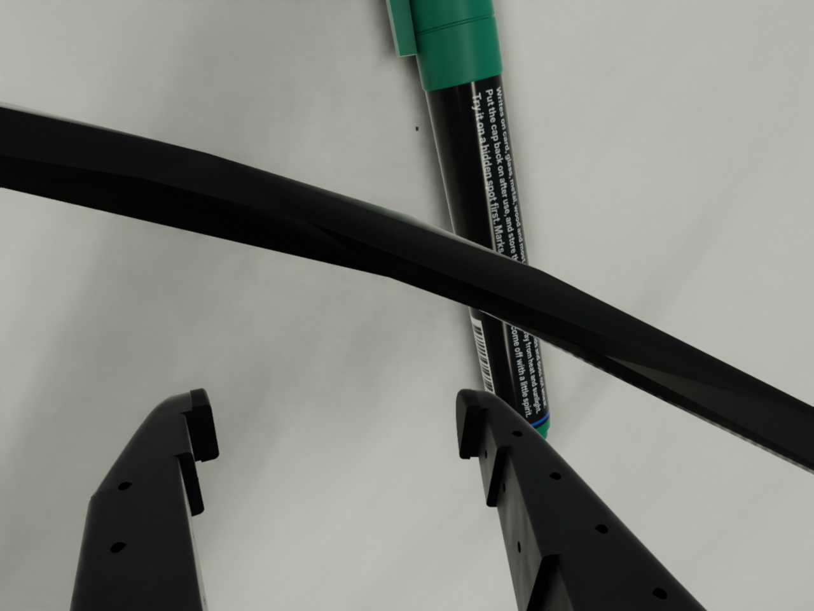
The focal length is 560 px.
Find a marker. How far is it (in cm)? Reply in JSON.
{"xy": [481, 152], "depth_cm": 11.9}
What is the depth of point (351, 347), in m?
0.149
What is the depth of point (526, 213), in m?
0.144
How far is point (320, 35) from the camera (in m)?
0.122
